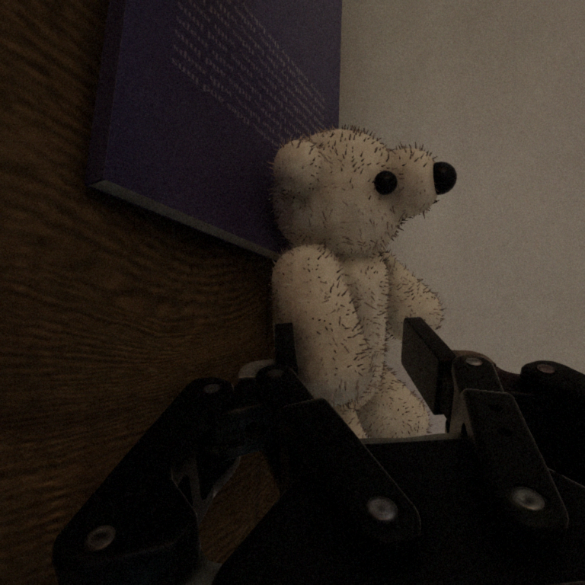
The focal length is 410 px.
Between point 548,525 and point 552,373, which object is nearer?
point 548,525

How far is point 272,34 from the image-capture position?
209 millimetres

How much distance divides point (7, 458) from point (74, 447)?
17 mm

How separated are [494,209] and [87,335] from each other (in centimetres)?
33.3

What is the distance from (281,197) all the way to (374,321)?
7.1cm

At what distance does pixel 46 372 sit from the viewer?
0.411ft

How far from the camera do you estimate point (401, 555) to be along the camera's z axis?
64mm

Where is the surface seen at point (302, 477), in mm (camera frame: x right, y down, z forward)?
(2, 38, 85)

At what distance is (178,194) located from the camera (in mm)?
150

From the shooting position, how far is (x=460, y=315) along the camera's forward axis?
0.360 metres

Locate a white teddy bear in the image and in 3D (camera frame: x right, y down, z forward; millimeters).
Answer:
(340, 180), at (20, -46, 167)

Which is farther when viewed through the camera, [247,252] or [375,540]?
[247,252]

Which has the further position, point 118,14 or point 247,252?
point 247,252

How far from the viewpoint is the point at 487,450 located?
8.1 cm

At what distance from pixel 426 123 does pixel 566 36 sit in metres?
0.119

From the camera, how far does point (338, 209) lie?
169 millimetres

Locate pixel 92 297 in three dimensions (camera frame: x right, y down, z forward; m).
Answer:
(-0.066, 0.002, 0.134)

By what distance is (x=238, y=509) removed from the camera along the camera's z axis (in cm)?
17.7
